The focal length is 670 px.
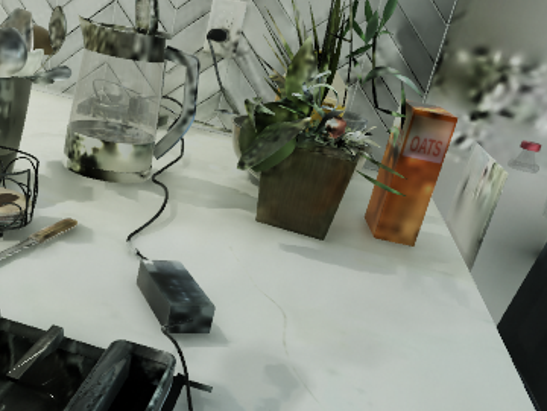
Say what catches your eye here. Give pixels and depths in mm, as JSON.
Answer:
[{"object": "clear glass kettle", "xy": [116, 102], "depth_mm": 1057}, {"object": "black power adapter", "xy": [166, 277], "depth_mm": 713}, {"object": "potted plant", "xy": [286, 159], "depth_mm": 1032}]

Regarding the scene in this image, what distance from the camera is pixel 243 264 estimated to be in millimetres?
893

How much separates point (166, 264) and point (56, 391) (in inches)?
9.03

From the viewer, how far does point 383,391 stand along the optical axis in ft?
2.194

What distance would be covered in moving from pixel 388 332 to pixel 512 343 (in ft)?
2.295

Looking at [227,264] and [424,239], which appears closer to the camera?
[227,264]

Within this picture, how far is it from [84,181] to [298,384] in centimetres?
57.4

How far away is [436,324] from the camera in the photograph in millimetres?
860

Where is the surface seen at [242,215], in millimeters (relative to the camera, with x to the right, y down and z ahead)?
(-52, 17, 1092)

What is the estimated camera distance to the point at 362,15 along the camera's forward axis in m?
1.580

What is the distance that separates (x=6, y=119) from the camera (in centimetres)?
93.0

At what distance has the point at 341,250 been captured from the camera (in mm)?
1043

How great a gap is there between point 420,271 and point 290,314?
12.56 inches

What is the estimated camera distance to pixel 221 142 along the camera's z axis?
5.189ft

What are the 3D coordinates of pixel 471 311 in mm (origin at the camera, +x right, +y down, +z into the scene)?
(254, 140, 934)

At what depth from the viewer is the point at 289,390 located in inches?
24.59

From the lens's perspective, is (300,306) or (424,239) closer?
(300,306)
